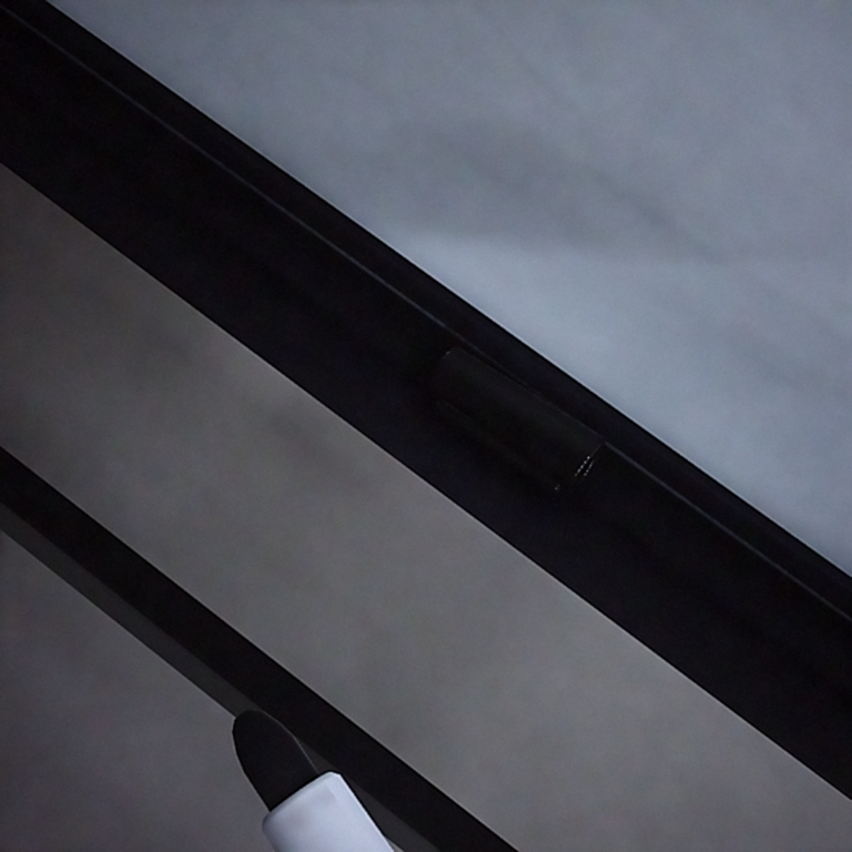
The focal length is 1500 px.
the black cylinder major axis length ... 39 millimeters
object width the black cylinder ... 15 millimeters
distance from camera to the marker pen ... 98 millimeters
